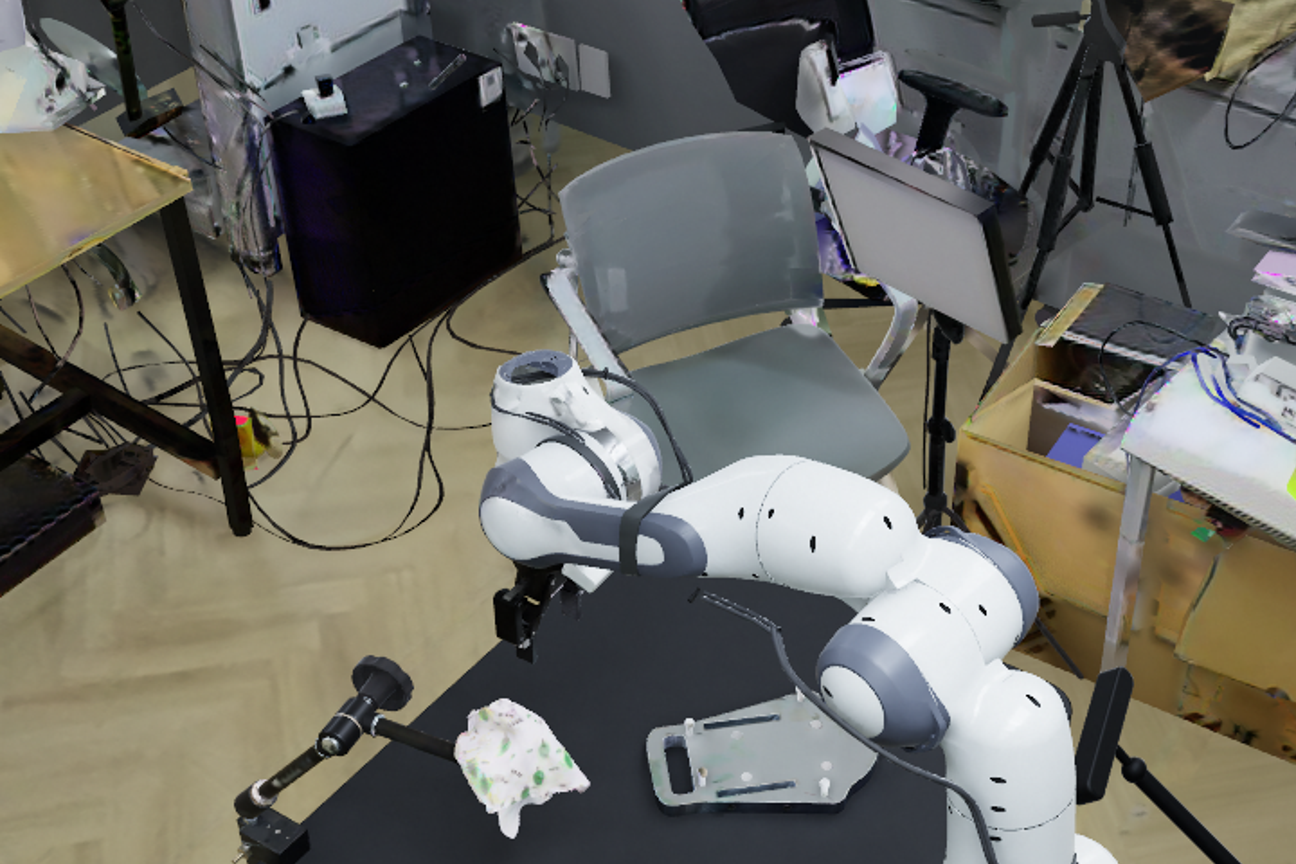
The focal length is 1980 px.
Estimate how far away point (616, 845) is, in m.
2.333
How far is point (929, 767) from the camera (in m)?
2.453
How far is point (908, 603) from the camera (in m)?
1.609
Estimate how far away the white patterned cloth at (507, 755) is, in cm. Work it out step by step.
True size ≈ 12.5 cm
Edges: (473, 709), (542, 802)
Size in pixels = √((542 - 473)² + (802 - 709)²) = 116 px
Distance = focal length · true size / size in pixels = 1980 · 12.5 / 116 = 213.4 cm
